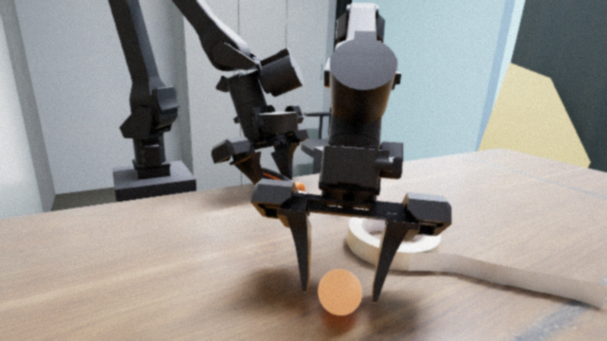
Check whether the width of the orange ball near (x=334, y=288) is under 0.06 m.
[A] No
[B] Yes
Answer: [B]
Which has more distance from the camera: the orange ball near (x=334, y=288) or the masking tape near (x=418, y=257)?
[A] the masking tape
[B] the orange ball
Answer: [A]
